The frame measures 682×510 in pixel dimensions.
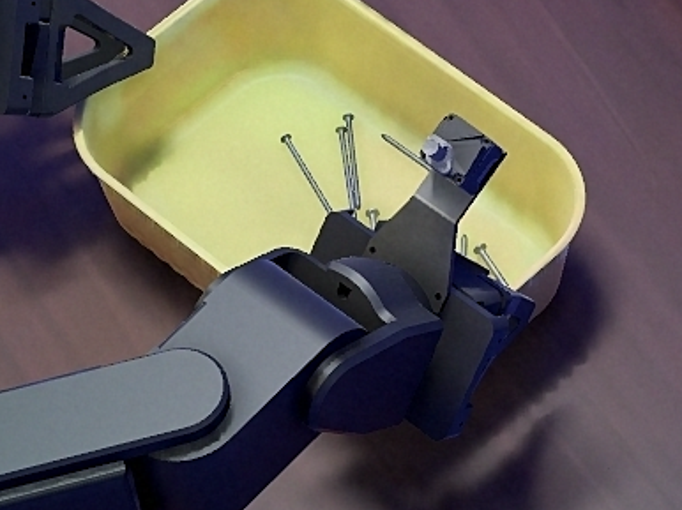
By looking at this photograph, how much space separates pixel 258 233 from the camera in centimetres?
176.1

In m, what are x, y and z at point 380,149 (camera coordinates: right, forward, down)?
(0.020, 1.789, -0.055)

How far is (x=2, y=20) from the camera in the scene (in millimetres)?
1675

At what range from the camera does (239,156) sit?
1.792m

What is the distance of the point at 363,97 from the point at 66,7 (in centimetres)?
18.3

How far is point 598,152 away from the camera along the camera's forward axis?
5.853 feet

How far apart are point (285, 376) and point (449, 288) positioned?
11.6 centimetres

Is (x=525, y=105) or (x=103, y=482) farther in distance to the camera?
(x=525, y=105)

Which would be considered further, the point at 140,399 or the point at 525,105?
the point at 525,105

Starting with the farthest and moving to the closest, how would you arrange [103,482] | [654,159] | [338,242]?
[654,159] → [338,242] → [103,482]

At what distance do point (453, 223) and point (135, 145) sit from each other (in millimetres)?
293

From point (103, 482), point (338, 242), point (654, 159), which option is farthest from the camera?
point (654, 159)

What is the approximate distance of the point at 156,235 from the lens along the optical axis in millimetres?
1722

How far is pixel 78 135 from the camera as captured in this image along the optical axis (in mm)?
1725

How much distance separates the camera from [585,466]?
166.9cm

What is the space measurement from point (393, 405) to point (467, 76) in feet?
0.835

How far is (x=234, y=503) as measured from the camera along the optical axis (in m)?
1.491

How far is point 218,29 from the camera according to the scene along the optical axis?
5.882 ft

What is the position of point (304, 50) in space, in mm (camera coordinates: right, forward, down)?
(-19, 1814, -107)

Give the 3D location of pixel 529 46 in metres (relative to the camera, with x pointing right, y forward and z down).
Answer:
(0.099, 1.830, -0.110)

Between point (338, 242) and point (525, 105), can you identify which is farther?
point (525, 105)

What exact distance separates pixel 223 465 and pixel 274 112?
38.2 cm

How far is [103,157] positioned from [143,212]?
0.260ft
